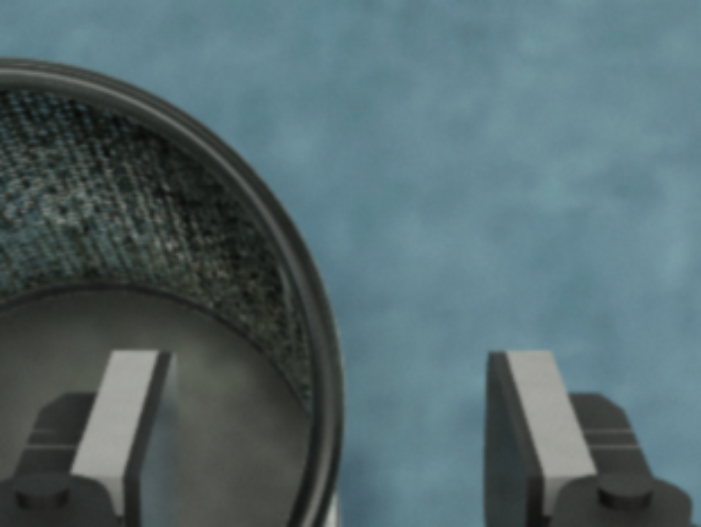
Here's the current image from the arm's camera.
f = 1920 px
Estimate how far from the lens the spot at 59,46 is.

35.1 cm.

Quick one: the spot at 532,469 or the spot at 344,125, which is farther out from the camera?

The spot at 344,125.

Is the spot at 265,229 further away from the camera than the black pen cup at 267,453?

No.

Tell me the distance between the camera and the spot at 498,417.

20.4 cm.

